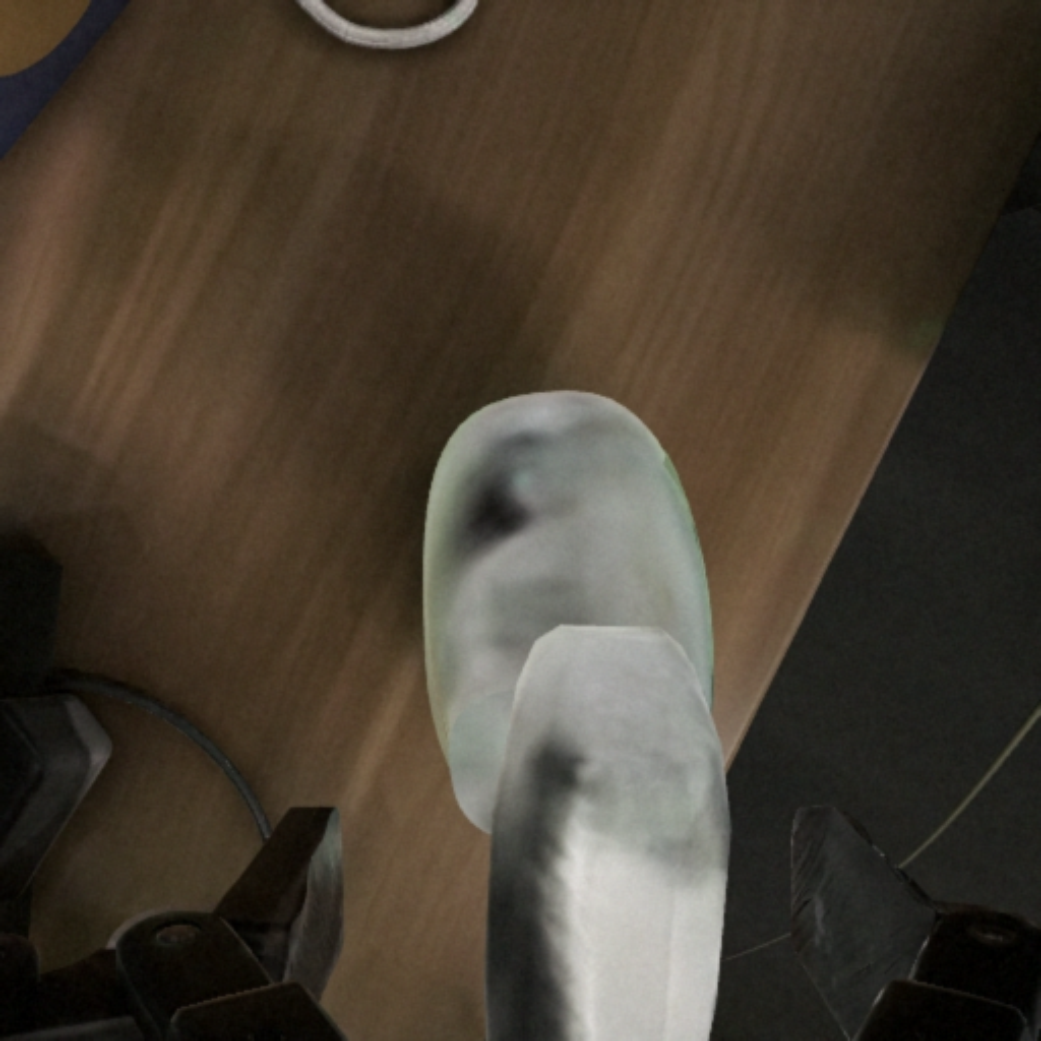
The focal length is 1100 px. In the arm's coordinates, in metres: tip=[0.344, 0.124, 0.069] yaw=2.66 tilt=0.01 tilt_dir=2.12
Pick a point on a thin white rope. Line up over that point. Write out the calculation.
Thin white rope: pixel (326, 17)
Where the gripper would land: (561, 808)
Offset right in the image ≈ -0.069 m
Offset up in the image ≈ 0.190 m
Image right, in the arm's axes = (cos(yaw), sin(yaw)) = (cos(2.66), sin(2.66)) = (-0.886, 0.463)
Image up, in the arm's axes = (-sin(yaw), cos(yaw)) = (-0.463, -0.886)
Move = offset right * image right + offset up * image up = -0.069 * (-0.886, 0.463) + 0.190 * (-0.463, -0.886) = (-0.027, -0.200) m
Target = tip + move = (0.344, 0.124) + (-0.027, -0.200) = (0.317, -0.076) m
Length of the move = sqrt((-0.027)^2 + (-0.200)^2) = 0.202 m
Lined up to begin with (within 0.02 m)? 0.202 >= 0.02, so no
